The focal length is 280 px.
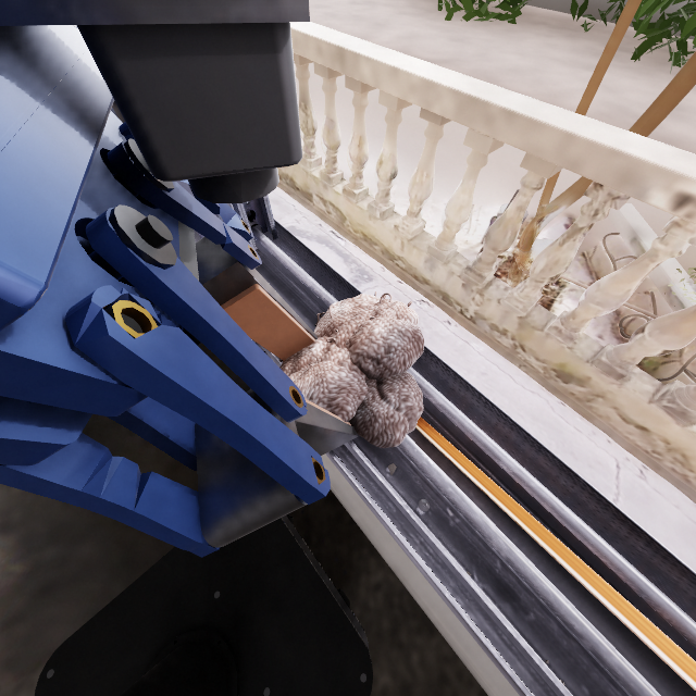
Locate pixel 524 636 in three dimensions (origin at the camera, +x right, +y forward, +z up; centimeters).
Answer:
(7.4, 11.5, -12.1)

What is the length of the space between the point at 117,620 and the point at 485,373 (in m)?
0.901

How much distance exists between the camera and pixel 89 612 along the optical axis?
34.13 inches

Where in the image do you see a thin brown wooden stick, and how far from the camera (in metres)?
[549, 539], 0.121 metres

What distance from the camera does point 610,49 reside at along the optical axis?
114.7cm

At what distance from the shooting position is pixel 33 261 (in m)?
0.022

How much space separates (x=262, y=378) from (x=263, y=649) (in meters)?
0.812

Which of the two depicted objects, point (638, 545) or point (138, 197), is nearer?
point (138, 197)

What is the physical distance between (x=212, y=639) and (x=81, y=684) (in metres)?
0.252

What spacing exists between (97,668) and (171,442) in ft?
2.985

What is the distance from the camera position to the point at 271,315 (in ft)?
0.387

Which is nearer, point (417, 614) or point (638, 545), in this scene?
point (638, 545)

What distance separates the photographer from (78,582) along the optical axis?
90.4cm

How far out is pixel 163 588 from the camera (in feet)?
2.008

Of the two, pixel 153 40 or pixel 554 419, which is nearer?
pixel 153 40

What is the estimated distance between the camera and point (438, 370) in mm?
160

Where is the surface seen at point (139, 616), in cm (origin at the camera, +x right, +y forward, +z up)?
(-44.5, 58.9, -57.3)

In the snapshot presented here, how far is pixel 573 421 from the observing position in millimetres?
176
